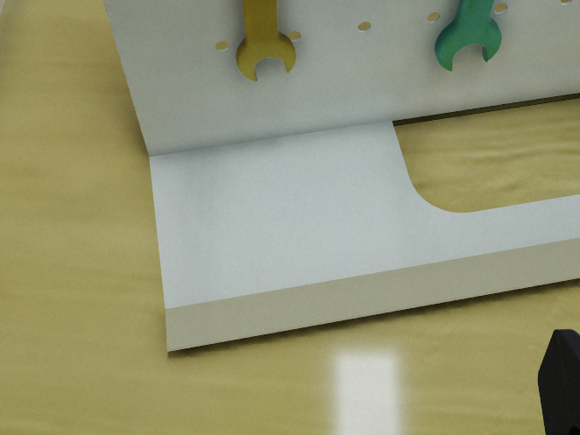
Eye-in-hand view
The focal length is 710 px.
From where this photo was taken, how far away is the spot at (146,129)? Round it. Tell me briefly.
Roughly 28 cm from the viewpoint.

Could you check if the spot at (56,82) is closer to the camera than 76 cm? Reply YES or NO.
YES

Distance of the spot at (55,49) from the lens? Round it. Answer in a sentence.
I'd say 32 cm.

